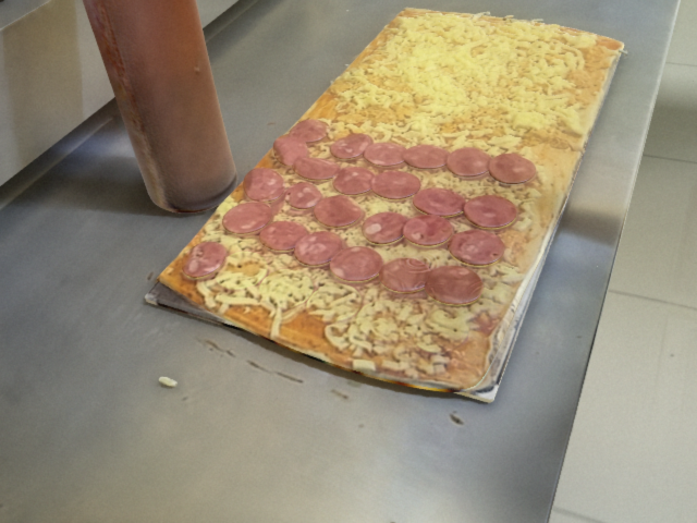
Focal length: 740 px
1. the depth at the orange sauce squeeze bottle at x=182, y=170?
21.8 inches
2. From the camera, how far is point x=120, y=95?
20.7 inches
3. Checking: how far is the thin baking tray at x=489, y=381 from my camera right now?
17.1 inches
4. From where this photo was taken, how far away is point x=196, y=289?
19.8 inches
5. Does the camera see point x=323, y=251 at a greater distance than point x=326, y=130? Yes or no?
no
6. I need the depth offset of point x=504, y=44 relative to the round meat slice at x=371, y=265, please.
9.4 inches
